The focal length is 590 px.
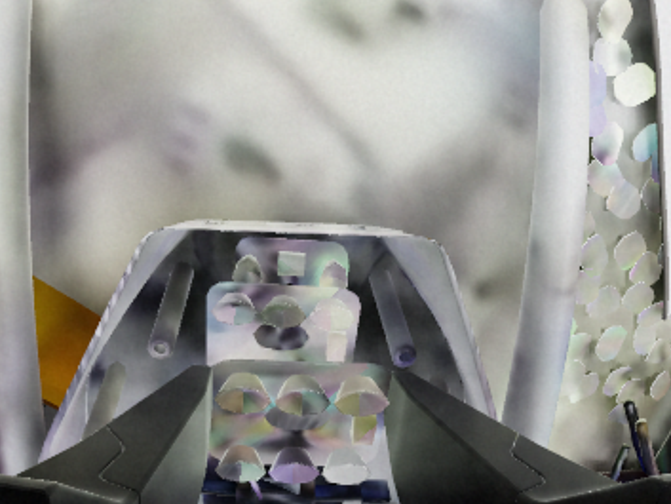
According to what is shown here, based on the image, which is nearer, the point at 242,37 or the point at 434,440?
the point at 434,440

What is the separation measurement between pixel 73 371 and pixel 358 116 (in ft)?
0.416

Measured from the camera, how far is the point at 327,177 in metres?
0.162

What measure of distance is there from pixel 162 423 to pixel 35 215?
109mm

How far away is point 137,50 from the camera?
0.463 ft

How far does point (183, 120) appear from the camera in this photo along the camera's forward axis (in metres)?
0.151

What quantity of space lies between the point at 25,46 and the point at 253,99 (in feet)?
0.200

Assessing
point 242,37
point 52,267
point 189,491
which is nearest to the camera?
point 189,491

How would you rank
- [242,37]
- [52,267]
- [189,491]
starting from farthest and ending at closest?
[52,267]
[242,37]
[189,491]

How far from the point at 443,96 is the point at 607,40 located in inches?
2.03

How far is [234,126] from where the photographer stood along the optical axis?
0.153 metres

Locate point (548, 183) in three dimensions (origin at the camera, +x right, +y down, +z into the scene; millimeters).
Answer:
(53, -16, 138)

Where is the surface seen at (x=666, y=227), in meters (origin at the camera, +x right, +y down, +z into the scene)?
(0.107, -0.008, 0.169)

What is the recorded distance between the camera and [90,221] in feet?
0.527

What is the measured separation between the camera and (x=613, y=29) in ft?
0.484

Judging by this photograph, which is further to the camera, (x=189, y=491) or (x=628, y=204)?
(x=628, y=204)

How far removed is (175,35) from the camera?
0.462 ft

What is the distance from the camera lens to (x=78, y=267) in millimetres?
167

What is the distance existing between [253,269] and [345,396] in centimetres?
4.3

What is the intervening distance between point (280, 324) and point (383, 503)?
64 millimetres

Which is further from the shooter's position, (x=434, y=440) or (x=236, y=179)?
(x=236, y=179)

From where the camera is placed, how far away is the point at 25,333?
0.433 feet

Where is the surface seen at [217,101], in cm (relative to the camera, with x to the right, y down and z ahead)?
(-3.1, -4.0, 15.0)
